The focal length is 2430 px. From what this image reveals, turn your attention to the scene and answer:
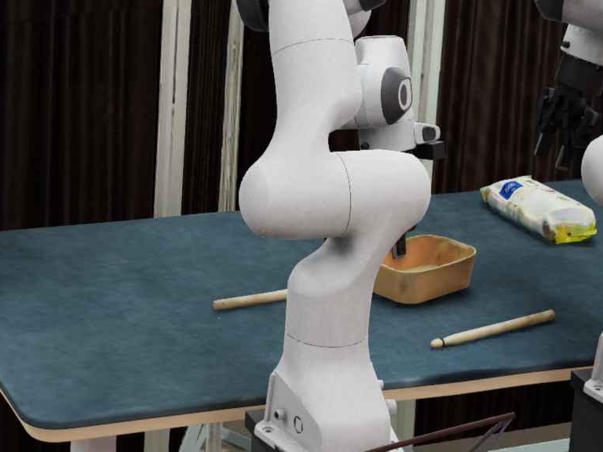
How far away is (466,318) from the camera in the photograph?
3.691 meters

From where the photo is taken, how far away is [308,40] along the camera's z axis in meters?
3.147

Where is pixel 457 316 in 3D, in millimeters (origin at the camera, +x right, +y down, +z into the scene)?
(237, 138, 3698)

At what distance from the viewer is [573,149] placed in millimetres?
3696

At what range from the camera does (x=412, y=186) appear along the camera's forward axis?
313.9 centimetres

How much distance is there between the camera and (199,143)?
421.7cm

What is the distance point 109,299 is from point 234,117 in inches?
38.01

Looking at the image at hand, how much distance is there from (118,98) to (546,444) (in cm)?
111.3

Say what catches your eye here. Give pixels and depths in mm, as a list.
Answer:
- wooden drumstick [447, 341]: 3581 mm

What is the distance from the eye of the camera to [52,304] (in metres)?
3.659

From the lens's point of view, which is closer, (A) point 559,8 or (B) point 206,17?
(A) point 559,8

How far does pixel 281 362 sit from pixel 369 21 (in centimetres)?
112.9

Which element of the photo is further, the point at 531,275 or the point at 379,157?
the point at 531,275

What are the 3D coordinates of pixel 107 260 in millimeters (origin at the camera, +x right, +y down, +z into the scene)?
(-306, 55, 3834)

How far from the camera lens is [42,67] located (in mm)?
3986

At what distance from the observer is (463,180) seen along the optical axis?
425.5 centimetres

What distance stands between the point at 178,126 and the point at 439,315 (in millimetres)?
652

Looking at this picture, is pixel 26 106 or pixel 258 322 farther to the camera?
pixel 26 106
